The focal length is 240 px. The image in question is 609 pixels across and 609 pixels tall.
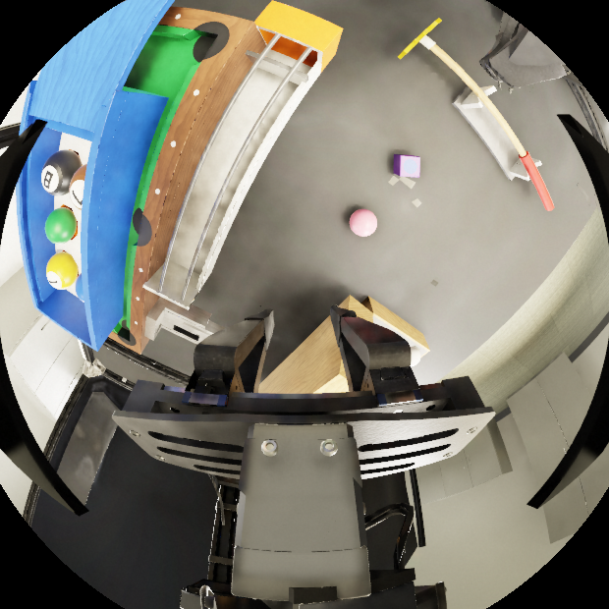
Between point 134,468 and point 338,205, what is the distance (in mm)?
684

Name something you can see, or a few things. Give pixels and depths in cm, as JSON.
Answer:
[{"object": "chalk", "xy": [408, 169], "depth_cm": 20.0}, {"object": "pink ball", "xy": [362, 225], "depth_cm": 23.3}, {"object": "pool table", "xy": [241, 108], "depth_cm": 12.3}, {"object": "green ball", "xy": [64, 228], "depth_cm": 11.3}]

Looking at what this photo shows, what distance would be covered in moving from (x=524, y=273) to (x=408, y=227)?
0.243 metres

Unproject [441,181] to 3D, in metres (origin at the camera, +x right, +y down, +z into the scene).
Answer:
(0.155, -0.140, 0.222)

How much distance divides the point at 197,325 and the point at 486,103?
36.9cm

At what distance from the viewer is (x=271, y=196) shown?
0.246 m

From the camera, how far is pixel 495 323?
1.150 ft

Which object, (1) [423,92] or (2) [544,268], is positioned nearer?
(1) [423,92]

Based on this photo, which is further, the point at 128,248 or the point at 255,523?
the point at 128,248

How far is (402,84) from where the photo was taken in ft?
0.527

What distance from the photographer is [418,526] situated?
557 millimetres

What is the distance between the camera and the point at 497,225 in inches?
9.61

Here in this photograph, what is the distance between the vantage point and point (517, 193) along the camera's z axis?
0.212 m

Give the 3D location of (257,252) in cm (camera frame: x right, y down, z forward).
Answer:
(-5.7, -6.3, 28.8)

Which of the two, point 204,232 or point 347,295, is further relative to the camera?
point 347,295

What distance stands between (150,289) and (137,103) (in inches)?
5.03

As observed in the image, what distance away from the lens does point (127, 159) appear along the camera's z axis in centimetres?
9.5

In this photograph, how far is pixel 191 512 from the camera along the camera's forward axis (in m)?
0.388
